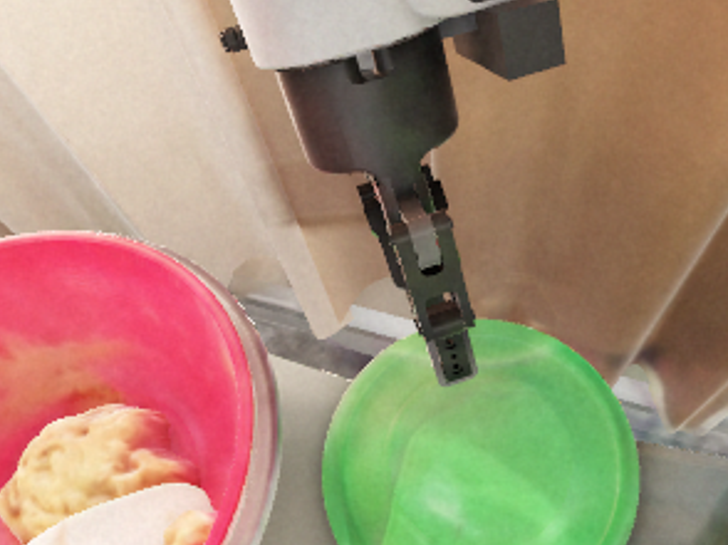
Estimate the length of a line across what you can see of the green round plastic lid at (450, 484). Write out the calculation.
Physical span ≈ 19.3 cm
Edges: (326, 510), (635, 448)
Apparent span = √((635 − 326)² + (510 − 448)²) = 315 px
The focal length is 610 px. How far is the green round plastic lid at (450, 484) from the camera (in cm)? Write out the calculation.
Depth = focal length × physical span ÷ apparent span = 610 × 19.3 ÷ 315 = 37.4 cm
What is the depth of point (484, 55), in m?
0.273
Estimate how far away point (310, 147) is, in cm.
27.0
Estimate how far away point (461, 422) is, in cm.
39.4
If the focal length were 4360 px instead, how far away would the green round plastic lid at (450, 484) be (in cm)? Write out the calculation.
Depth = focal length × physical span ÷ apparent span = 4360 × 19.3 ÷ 315 = 267.1 cm
